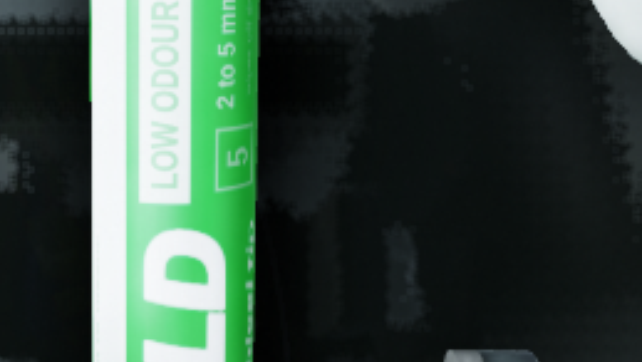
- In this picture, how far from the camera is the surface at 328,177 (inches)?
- Roughly 5.0in.
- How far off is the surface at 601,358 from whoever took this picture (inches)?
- I'd say 5.4in.
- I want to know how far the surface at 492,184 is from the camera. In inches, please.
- Somewhere near 5.2in.
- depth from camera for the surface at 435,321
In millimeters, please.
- About 134mm from the camera.
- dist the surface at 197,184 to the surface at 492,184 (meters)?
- My estimate is 0.040m.
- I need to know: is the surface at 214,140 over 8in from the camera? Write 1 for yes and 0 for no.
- 0
